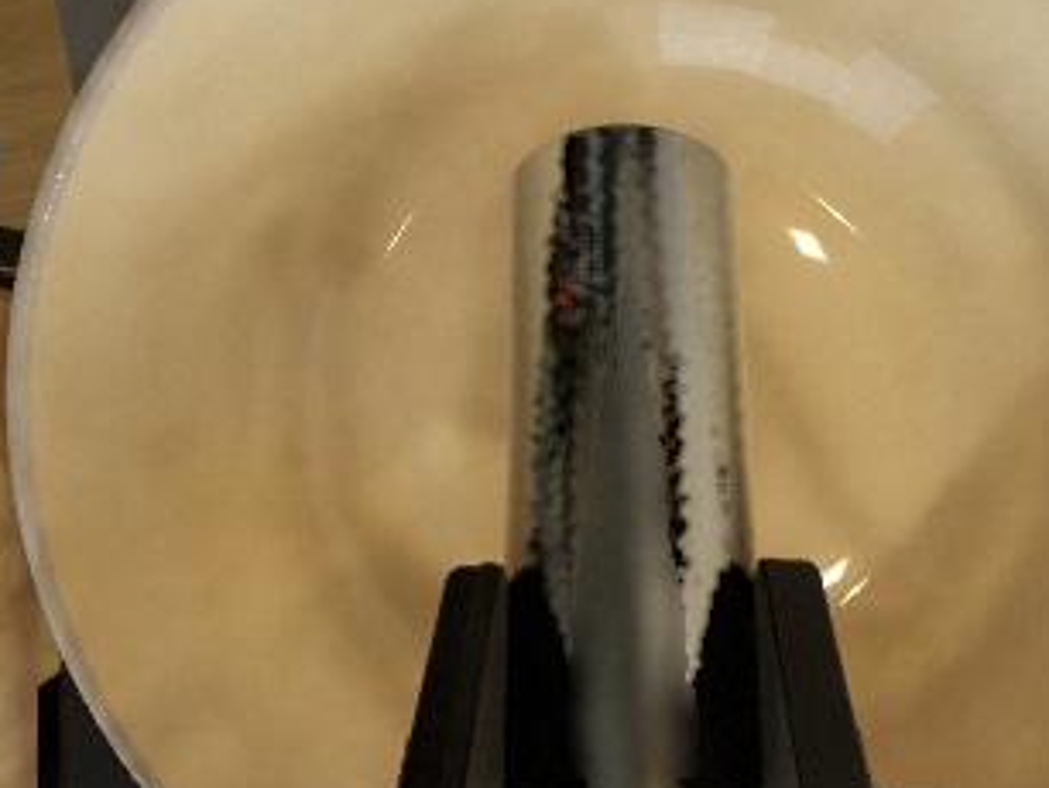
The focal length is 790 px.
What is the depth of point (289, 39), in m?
0.11
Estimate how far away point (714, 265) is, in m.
0.10
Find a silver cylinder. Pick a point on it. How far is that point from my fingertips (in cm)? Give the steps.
Where the fingertips would meet: at (632, 613), depth ≈ 9.7 cm
Silver cylinder: at (635, 543), depth ≈ 8.6 cm
Ahead = object depth - fingertip depth = 8.6 - 9.7 = -1.1 cm
Right of the fingertips ≈ 0.0 cm
Down from the fingertips ≈ -0.9 cm
Distance = sqrt(ahead^2 + right^2 + down^2) = sqrt((-1.1)^2 + 0.0^2 + (-0.9)^2) = 1.4 cm
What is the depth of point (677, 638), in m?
0.08
